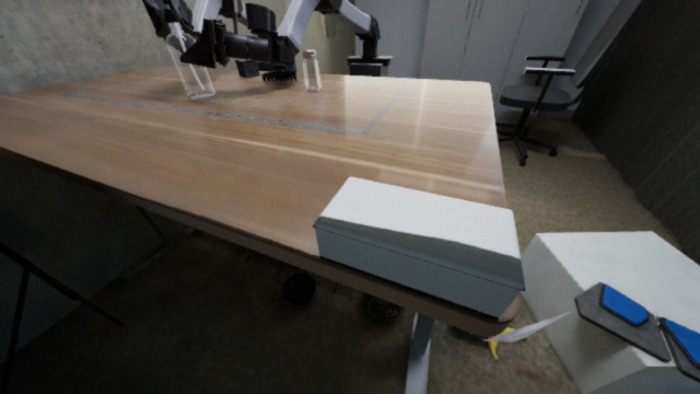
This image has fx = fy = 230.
- Jaw opening for the white box seen at (381, 233)?
- 7.9 centimetres
- dist the white box seen at (381, 233) to the black hair clip seen at (276, 74)?
- 77.4 centimetres
- Before I go further, how long is the white box seen at (381, 233)?
- 13.9 centimetres
